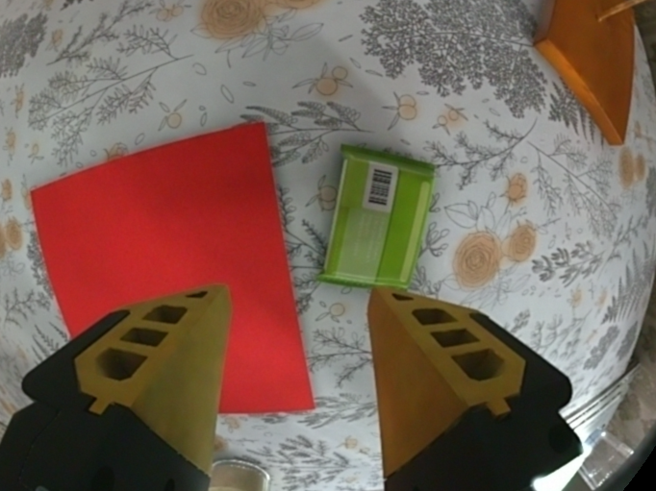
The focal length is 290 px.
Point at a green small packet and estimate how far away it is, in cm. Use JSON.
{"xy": [383, 228], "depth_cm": 14.2}
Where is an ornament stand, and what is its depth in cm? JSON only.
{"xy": [597, 91], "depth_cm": 12.1}
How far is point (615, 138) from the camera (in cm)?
13.1
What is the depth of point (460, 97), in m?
0.146
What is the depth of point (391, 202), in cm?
14.0
